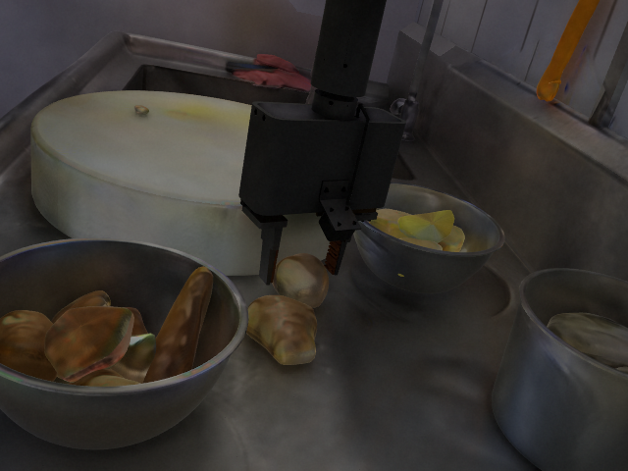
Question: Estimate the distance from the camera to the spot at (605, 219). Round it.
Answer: Roughly 61 cm

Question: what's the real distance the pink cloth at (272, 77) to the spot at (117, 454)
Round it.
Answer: Roughly 113 cm

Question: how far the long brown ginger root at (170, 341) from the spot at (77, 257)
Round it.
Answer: Roughly 10 cm

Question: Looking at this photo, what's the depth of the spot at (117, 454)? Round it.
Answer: Roughly 38 cm

